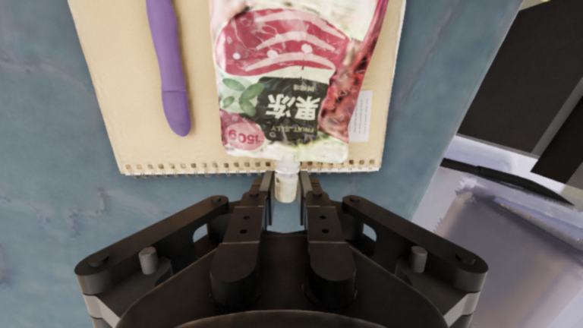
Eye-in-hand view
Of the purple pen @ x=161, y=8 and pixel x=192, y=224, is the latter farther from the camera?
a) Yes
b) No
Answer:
b
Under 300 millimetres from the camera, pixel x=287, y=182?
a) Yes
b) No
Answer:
a
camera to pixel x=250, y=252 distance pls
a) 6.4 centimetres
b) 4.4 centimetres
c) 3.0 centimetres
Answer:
a
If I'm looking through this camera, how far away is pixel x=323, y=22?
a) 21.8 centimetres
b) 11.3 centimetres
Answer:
b
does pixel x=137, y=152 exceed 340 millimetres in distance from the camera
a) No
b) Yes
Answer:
a
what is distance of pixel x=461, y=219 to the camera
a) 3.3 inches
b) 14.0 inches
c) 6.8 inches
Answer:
b
